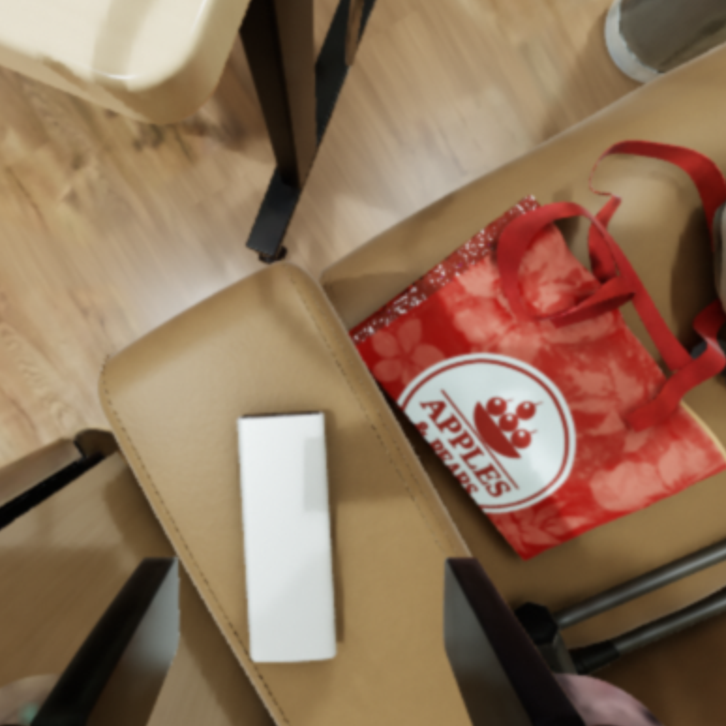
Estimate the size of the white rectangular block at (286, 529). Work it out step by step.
Physical size: about 9.3 cm
Edge pixels: (280, 412), (294, 662)
Size in the image = sqrt((294 - 280)^2 + (662 - 412)^2) = 250 px
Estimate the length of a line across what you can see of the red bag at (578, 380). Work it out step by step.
Physical size: about 28.9 cm
Edge pixels: (469, 238), (667, 496)
Size in the image = sqrt((667 - 469)^2 + (496 - 238)^2) = 325 px
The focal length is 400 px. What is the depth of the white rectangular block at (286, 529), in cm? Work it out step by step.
Distance from the camera = focal length * physical size / size in the image = 400 * 9.3 / 250 = 14.9 cm
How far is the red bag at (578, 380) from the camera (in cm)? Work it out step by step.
Distance from the camera = focal length * physical size / size in the image = 400 * 28.9 / 325 = 35.6 cm
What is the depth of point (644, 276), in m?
0.375
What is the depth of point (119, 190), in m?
0.835
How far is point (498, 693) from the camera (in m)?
0.062
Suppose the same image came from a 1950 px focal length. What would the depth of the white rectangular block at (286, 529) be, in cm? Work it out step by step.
Distance from the camera = focal length * physical size / size in the image = 1950 * 9.3 / 250 = 72.5 cm
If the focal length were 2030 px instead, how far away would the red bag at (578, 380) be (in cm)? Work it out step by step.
Distance from the camera = focal length * physical size / size in the image = 2030 * 28.9 / 325 = 180.5 cm
